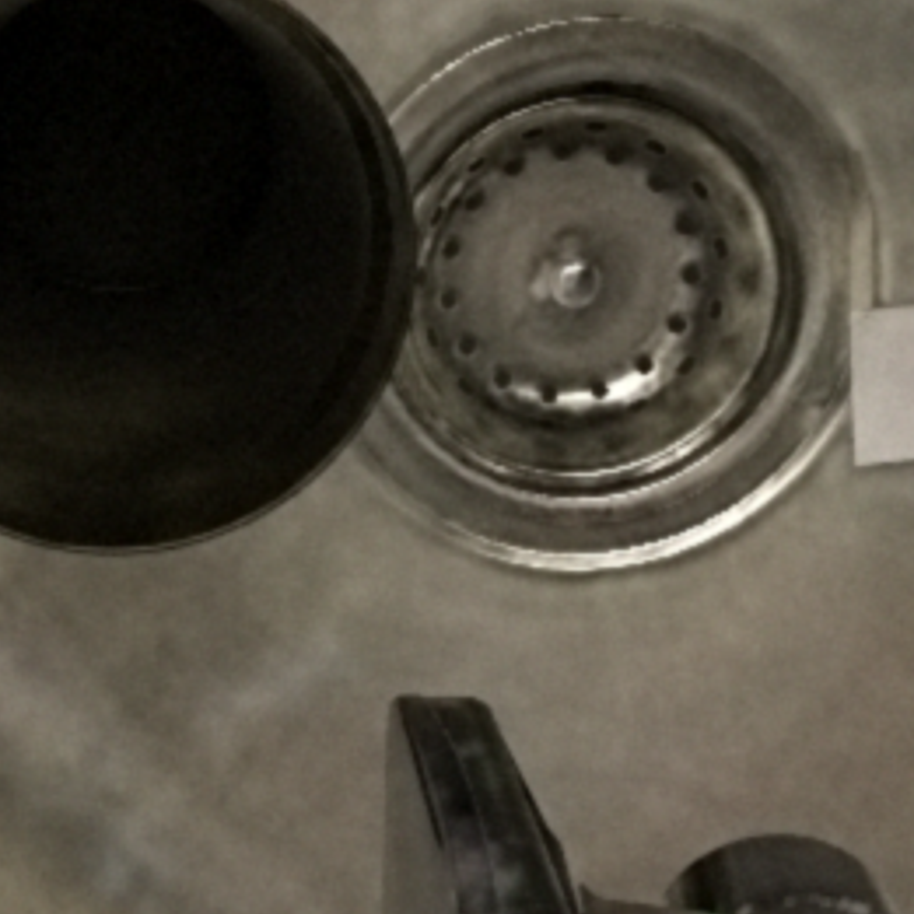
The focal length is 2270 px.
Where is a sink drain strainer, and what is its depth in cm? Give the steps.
Position in the image: (534, 299)
Endpoints: (575, 479), (611, 91)
Span in pixels = √((611 - 575)² + (479 - 91)²) = 390 px
Actual span ≈ 8.2 cm
Depth = focal length × actual span / span in pixels = 2270 × 8.2 / 390 = 47.7 cm
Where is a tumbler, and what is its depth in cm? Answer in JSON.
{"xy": [124, 162], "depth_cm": 44.9}
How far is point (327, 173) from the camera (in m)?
0.38
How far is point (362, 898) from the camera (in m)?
0.51
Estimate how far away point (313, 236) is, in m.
0.39
